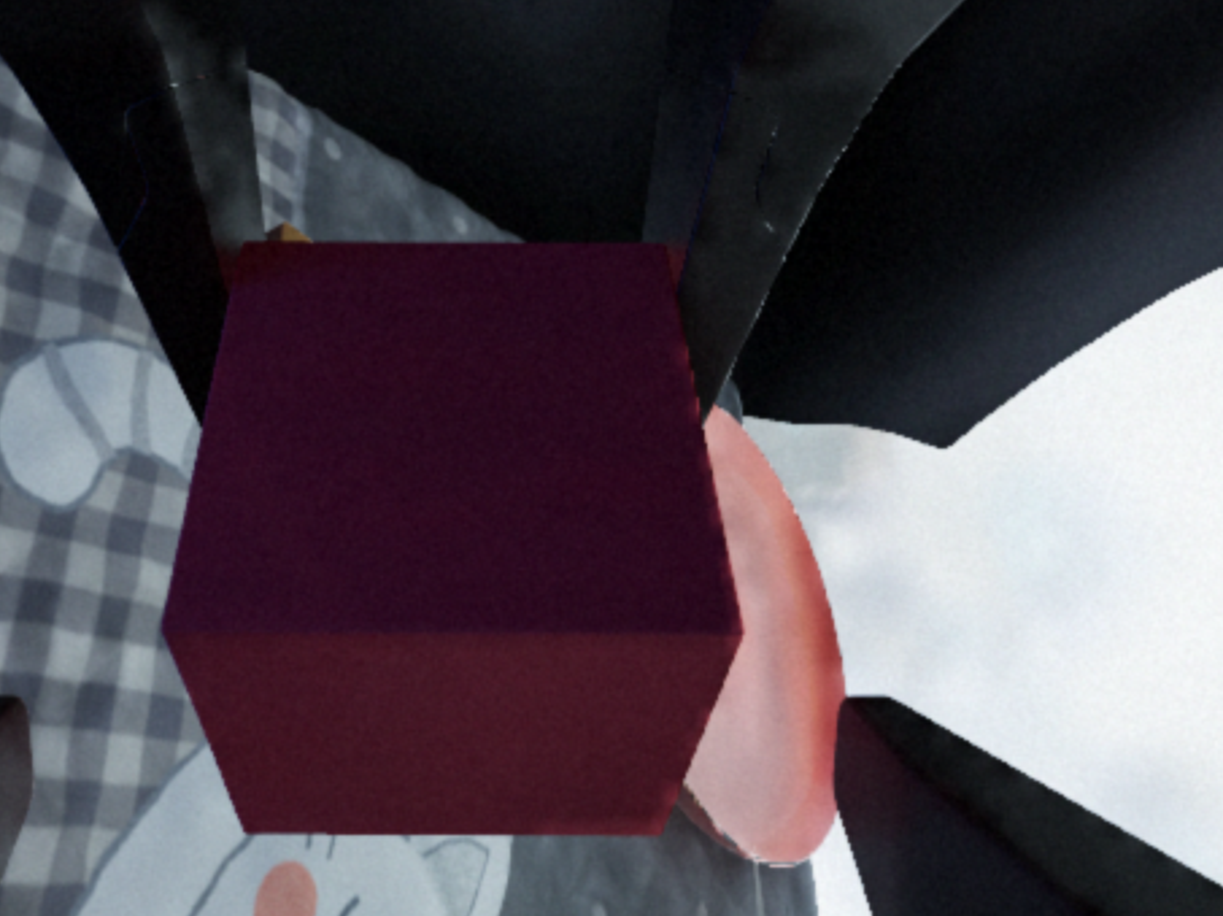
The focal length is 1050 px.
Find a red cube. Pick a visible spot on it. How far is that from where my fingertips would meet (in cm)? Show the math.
Where the fingertips would meet: at (434, 751), depth ≈ 9.4 cm
Red cube: at (360, 649), depth ≈ 9.1 cm
Forward = object depth - fingertip depth = 9.1 - 9.4 = -0.3 cm
Right of the fingertips ≈ -0.6 cm
Down from the fingertips ≈ -1.0 cm
Straight-line distance = √(forward² + right² + down²) = √((-0.3)² + (-0.6)² + (-1.0)²) = 1.2 cm
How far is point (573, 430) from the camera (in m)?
0.103
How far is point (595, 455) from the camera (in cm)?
10.1
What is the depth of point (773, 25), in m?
0.100
